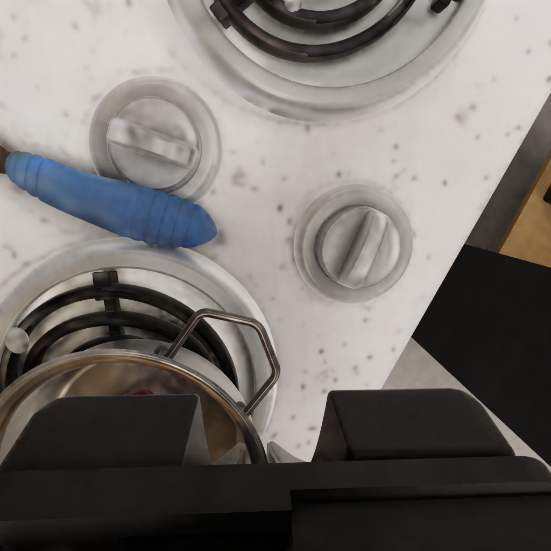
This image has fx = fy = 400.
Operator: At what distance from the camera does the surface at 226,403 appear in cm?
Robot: Around 13.2 cm.
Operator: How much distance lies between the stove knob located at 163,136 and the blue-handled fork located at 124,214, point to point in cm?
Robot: Around 3.3 cm.
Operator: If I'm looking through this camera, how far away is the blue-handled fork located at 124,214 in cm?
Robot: Around 15.3 cm.
